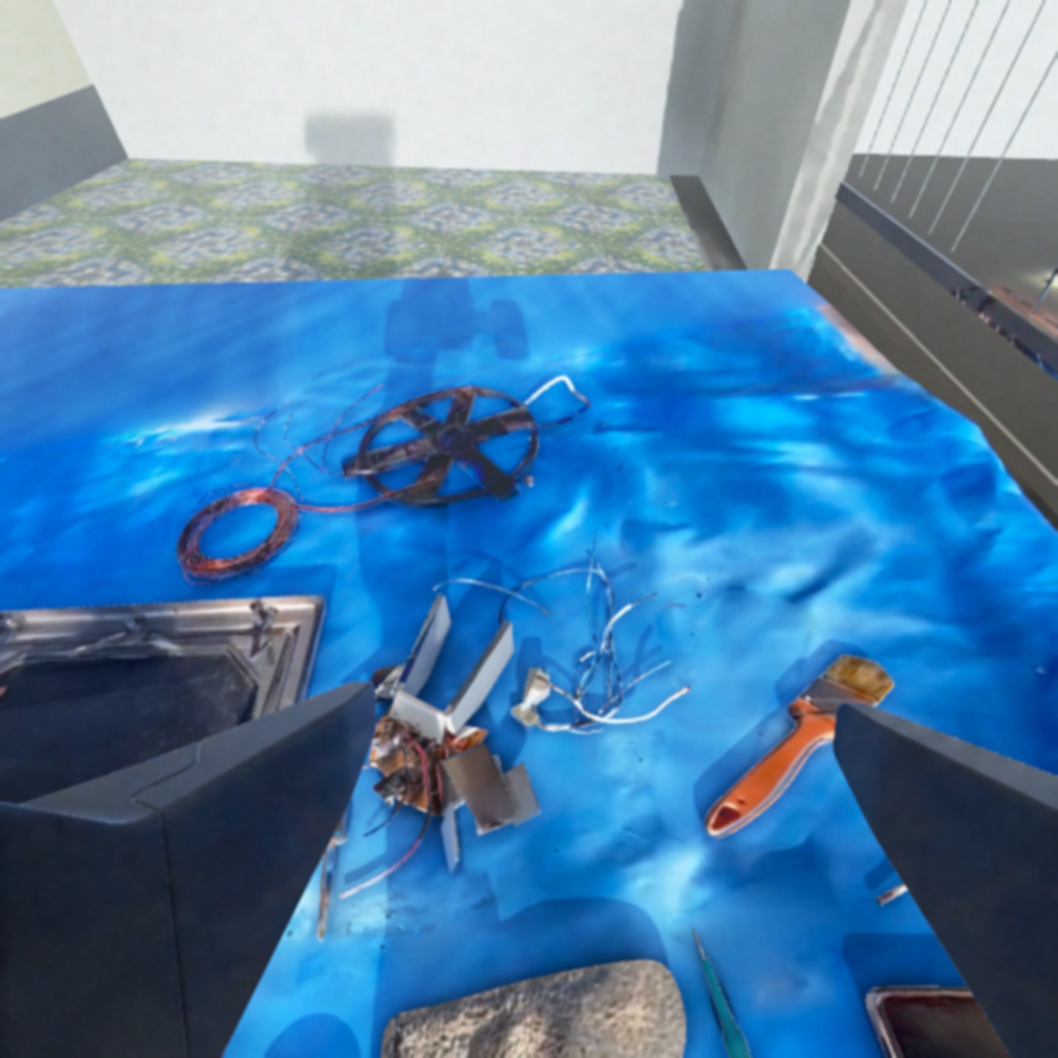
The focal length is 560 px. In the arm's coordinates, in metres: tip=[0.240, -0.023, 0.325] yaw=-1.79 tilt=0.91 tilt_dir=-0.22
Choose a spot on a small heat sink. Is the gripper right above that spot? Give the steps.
Small heat sink: at (505, 802)
Spot straight below the gripper: (557, 924)
Gap right in the picture ~ -0.034 m
Gap up in the picture ~ 0.058 m
Picture right, in the arm's axes = (cos(yaw), sin(yaw)) = (cos(-1.79), sin(-1.79)) = (-0.217, -0.976)
Picture up, in the arm's axes = (-sin(yaw), cos(yaw)) = (0.976, -0.217)
Move = gap right * picture right + gap up * picture up = -0.034 * (-0.217, -0.976) + 0.058 * (0.976, -0.217) = (0.064, 0.021) m
New position = tip + move = (0.240, -0.023) + (0.064, 0.021) = (0.304, -0.002) m
Length of the move = sqrt(0.064**2 + 0.021**2) = 0.067 m
Lined up (within 0.02 m)? 0.067 >= 0.02, so no
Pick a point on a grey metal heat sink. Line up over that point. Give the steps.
Grey metal heat sink: at (460, 706)
Spot straight below the gripper: (557, 924)
Gap right in the picture ~ -0.067 m
Gap up in the picture ~ 0.109 m
Picture right, in the arm's axes = (cos(yaw), sin(yaw)) = (cos(-1.79), sin(-1.79)) = (-0.217, -0.976)
Picture up, in the arm's axes = (-sin(yaw), cos(yaw)) = (0.976, -0.217)
Move = gap right * picture right + gap up * picture up = -0.067 * (-0.217, -0.976) + 0.109 * (0.976, -0.217) = (0.121, 0.042) m
New position = tip + move = (0.240, -0.023) + (0.121, 0.042) = (0.361, 0.019) m
Length of the move = sqrt(0.121**2 + 0.042**2) = 0.128 m
Lined up before the move (within 0.02 m)? 0.128 >= 0.02, so no
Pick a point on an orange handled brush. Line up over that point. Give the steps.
Orange handled brush: at (748, 800)
Spot straight below the gripper: (557, 924)
Gap right in the picture ~ 0.118 m
Gap up in the picture ~ 0.069 m
Picture right, in the arm's axes = (cos(yaw), sin(yaw)) = (cos(-1.79), sin(-1.79)) = (-0.217, -0.976)
Picture up, in the arm's axes = (-sin(yaw), cos(yaw)) = (0.976, -0.217)
Move = gap right * picture right + gap up * picture up = 0.118 * (-0.217, -0.976) + 0.069 * (0.976, -0.217) = (0.042, -0.130) m
New position = tip + move = (0.240, -0.023) + (0.042, -0.130) = (0.282, -0.153) m
Length of the move = sqrt(0.042**2 + (-0.130)**2) = 0.137 m
Lined up before the move (within 0.02 m)? 0.137 >= 0.02, so no
